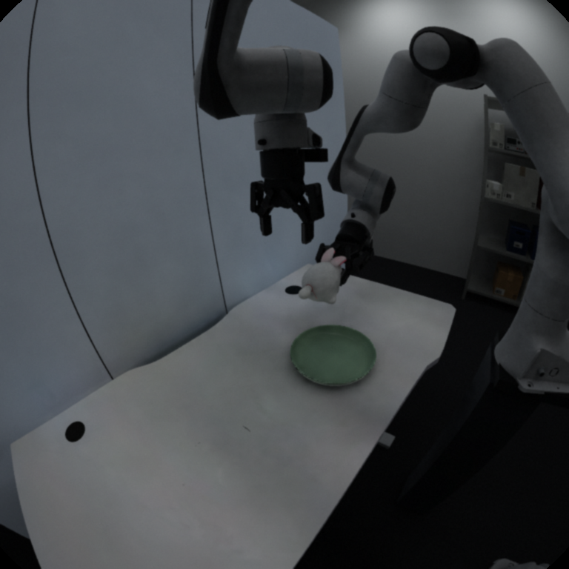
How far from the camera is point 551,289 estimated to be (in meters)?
0.282

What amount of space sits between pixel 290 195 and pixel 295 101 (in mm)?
166

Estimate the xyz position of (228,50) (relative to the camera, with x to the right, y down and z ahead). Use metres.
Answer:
(-0.058, -0.241, 0.196)

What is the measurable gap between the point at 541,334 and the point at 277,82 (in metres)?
0.568

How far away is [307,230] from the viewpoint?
0.440 meters

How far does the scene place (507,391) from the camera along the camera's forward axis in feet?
1.172

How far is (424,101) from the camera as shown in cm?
39.0

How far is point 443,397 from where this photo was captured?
1237mm

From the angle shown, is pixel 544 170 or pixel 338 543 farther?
pixel 338 543

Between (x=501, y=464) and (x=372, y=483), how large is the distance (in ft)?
2.238

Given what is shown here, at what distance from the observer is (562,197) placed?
20.7 centimetres

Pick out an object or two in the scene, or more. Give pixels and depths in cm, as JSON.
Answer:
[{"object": "white rabbit doll", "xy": [325, 287], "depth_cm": 55.7}, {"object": "green plate", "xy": [344, 350], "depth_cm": 62.4}]

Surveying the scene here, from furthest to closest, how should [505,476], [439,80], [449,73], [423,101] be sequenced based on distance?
[505,476]
[423,101]
[439,80]
[449,73]

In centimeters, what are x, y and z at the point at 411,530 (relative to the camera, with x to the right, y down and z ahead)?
(50.7, 98.3, 65.1)

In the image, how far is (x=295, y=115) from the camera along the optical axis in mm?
350

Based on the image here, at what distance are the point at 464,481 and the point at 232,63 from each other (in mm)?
1063

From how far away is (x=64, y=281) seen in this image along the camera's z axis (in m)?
0.427

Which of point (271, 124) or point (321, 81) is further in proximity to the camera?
point (271, 124)
